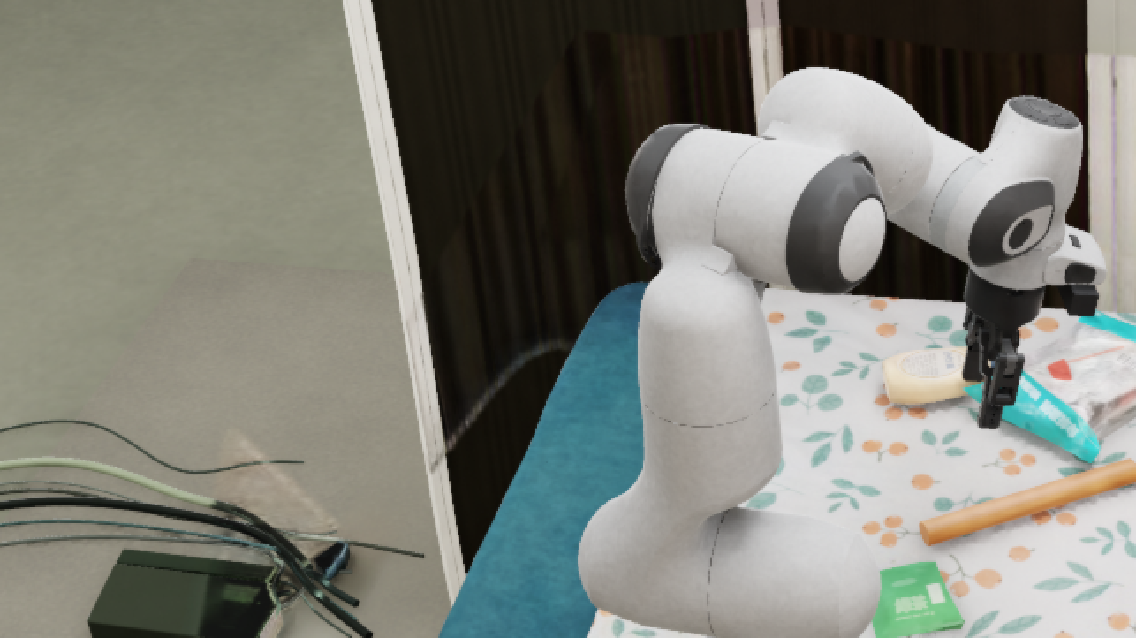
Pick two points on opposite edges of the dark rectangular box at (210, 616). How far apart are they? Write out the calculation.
Actual size ~ 29.2 cm
Edge pixels: (95, 601), (282, 626)
Size in pixels = sqrt((282 - 95)**2 + (626 - 601)**2) = 189 px
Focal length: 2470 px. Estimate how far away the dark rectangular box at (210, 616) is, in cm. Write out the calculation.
Depth = focal length * actual size / size in pixels = 2470 * 29.2 / 189 = 381.6 cm
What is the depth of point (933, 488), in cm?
264.5
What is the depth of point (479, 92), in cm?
318.4
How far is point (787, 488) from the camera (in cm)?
267.5
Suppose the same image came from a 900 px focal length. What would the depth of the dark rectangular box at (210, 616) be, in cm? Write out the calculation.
Depth = focal length * actual size / size in pixels = 900 * 29.2 / 189 = 139.0 cm
